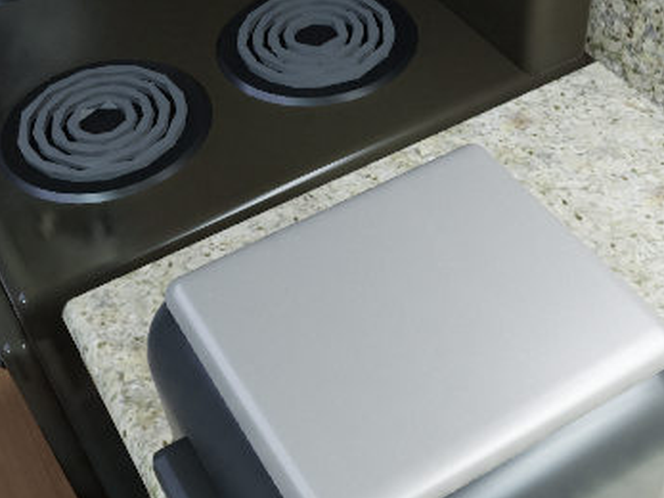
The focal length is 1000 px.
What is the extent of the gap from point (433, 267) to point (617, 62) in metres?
0.529

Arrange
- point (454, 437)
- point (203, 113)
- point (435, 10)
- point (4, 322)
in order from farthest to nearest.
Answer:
point (435, 10) > point (203, 113) > point (4, 322) > point (454, 437)

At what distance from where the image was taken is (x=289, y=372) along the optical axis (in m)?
0.558

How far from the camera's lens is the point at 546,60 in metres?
1.026

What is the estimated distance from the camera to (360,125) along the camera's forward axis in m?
1.000

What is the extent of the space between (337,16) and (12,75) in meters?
0.363

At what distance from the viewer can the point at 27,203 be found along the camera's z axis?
3.149 ft

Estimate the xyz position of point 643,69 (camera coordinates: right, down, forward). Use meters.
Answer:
(0.312, -0.179, 0.998)

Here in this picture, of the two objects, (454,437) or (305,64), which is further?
(305,64)

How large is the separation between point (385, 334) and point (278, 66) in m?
0.552

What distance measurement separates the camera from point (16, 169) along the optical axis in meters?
0.989

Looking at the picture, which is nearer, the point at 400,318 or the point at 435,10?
the point at 400,318

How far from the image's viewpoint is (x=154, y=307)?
2.876ft

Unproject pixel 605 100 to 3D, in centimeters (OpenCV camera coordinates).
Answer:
(27.9, -15.1, 101.6)

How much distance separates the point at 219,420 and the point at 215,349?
40 millimetres

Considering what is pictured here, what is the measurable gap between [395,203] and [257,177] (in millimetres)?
341

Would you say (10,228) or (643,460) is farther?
(10,228)

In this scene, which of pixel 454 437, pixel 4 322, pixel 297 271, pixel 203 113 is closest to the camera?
pixel 454 437

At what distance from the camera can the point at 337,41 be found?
3.539 feet

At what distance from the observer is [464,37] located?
1085 mm

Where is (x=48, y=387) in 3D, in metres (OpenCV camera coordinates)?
(-0.274, 0.134, 0.969)

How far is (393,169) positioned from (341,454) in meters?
0.490

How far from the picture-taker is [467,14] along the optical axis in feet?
3.571
